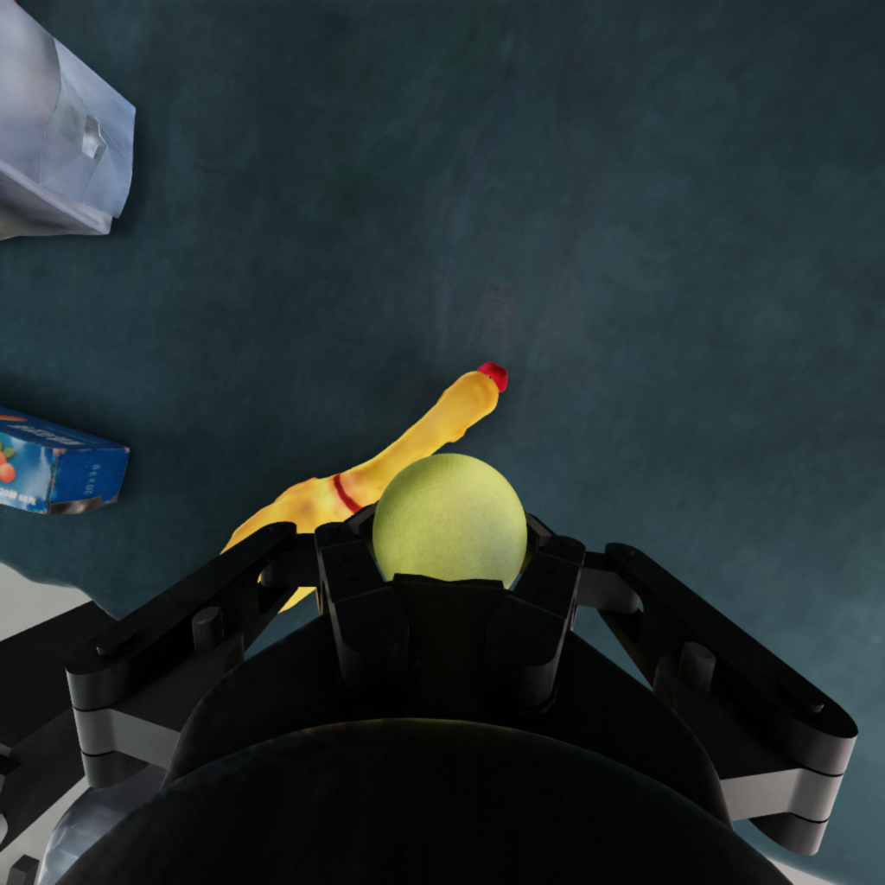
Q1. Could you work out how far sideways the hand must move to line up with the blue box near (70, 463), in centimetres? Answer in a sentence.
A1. Compared with the fingertips, the blue box near (70, 463) sits off to the side by 28.4 cm left.

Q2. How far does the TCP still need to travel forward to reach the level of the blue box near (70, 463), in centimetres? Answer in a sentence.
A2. Only counting the approach direction, the blue box near (70, 463) is forward of the fingertip plane by 5.5 cm.

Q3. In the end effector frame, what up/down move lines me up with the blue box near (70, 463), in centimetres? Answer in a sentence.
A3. The up/down offset of the blue box near (70, 463) from the tool axis, in the gripper's frame, is 1.3 cm up.

